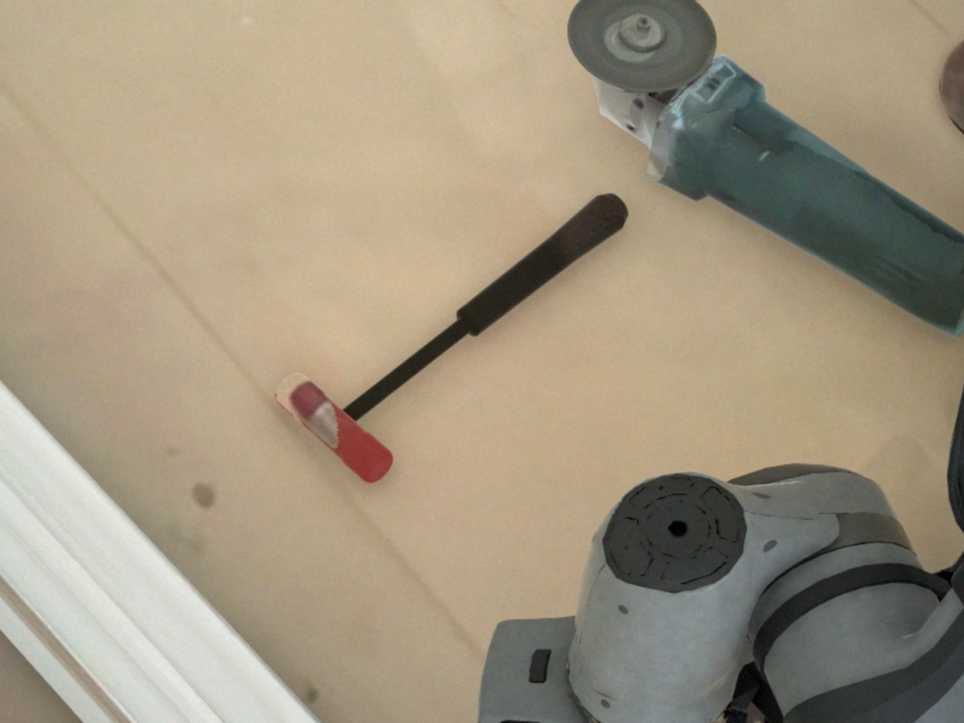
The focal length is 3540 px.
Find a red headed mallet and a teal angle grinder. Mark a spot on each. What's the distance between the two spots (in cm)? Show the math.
Red headed mallet: at (514, 286), depth ≈ 237.2 cm
Teal angle grinder: at (700, 118), depth ≈ 240.4 cm
Difference across the image ≈ 17.1 cm
Depth difference = 240.4 - 237.2 = 3.2 cm
Total distance = sqrt(difference across the image^2 + depth difference^2) = sqrt(17.1^2 + 3.2^2) = 17.4 cm
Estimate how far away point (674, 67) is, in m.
2.416
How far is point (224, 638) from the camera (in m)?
2.150
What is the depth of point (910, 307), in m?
2.380
